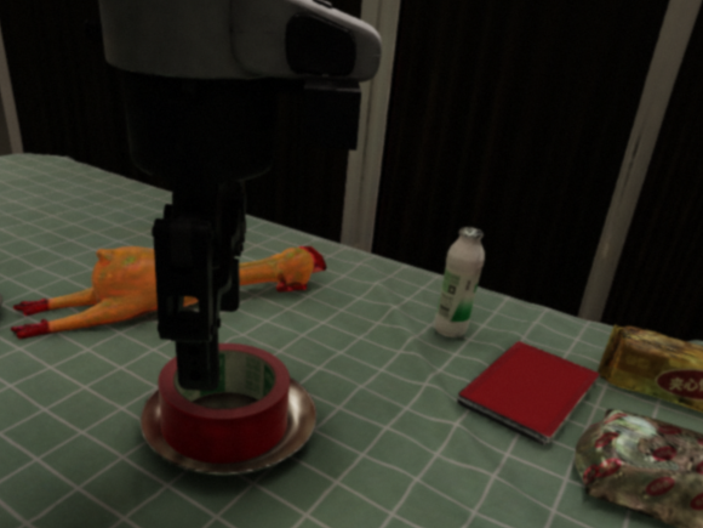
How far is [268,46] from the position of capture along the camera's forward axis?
0.268 metres

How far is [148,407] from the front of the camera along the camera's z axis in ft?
1.520

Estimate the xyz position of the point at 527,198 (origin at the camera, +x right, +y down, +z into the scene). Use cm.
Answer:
(30.6, -10.9, 106.0)

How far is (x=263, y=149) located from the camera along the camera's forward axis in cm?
30.3

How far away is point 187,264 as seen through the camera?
10.69 inches

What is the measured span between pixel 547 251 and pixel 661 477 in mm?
729

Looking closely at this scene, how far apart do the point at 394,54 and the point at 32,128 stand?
93.9 cm

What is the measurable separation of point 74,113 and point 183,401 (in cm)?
117.3

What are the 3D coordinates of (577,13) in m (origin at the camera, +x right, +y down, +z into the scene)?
(0.336, -0.367, 0.945)

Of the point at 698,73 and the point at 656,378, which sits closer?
the point at 656,378

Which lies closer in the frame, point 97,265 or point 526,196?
point 97,265

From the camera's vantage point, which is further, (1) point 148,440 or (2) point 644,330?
(2) point 644,330

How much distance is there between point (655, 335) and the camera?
579 millimetres

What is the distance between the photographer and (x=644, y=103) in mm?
1011

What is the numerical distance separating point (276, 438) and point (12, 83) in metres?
1.275

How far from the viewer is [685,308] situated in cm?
92.4

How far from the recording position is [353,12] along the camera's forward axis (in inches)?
37.40

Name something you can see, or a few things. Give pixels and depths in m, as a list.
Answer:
- shallow silver dish [302,432]: 0.460 m
- red tape roll [249,424]: 0.416 m
- orange rubber chicken [116,283]: 0.581 m
